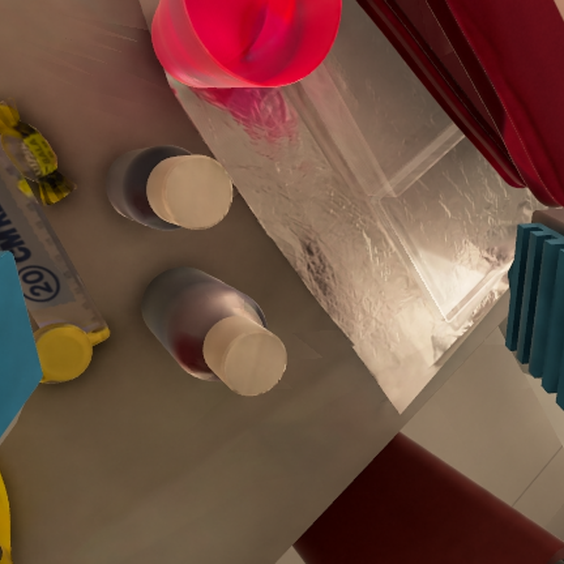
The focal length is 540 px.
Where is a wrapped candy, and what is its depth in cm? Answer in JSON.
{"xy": [26, 154], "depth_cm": 24.3}
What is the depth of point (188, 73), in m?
0.242
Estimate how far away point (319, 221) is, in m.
0.326
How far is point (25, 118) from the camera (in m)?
0.250
